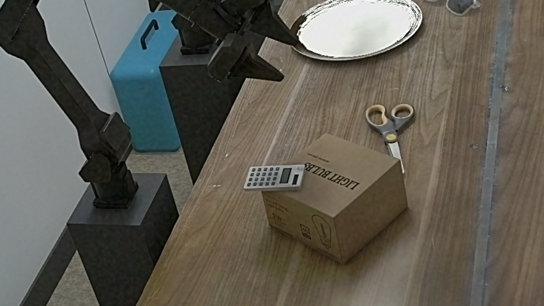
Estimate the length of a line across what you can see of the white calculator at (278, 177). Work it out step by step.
Real span ≈ 8.7 cm
Endpoints: (246, 179), (303, 177)
Span in the image = √((303 − 246)² + (179 − 177)²) = 57 px
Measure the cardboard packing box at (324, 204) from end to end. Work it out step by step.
Real span ≈ 18.5 cm
Endpoints: (290, 236), (381, 152)
Span in the image = √((381 − 290)² + (236 − 152)²) = 124 px
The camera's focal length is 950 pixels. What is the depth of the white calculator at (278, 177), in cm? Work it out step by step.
Distance = focal length × real span ÷ span in the image = 950 × 8.7 ÷ 57 = 145.0 cm
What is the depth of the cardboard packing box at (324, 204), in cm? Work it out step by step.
Distance = focal length × real span ÷ span in the image = 950 × 18.5 ÷ 124 = 141.7 cm
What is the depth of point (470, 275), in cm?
129.8
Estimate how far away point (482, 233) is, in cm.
135.7
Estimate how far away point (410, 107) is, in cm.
162.7
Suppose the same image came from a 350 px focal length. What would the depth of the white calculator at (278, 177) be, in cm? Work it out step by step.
Distance = focal length × real span ÷ span in the image = 350 × 8.7 ÷ 57 = 53.4 cm
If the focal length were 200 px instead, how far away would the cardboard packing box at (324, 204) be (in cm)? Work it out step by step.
Distance = focal length × real span ÷ span in the image = 200 × 18.5 ÷ 124 = 29.8 cm
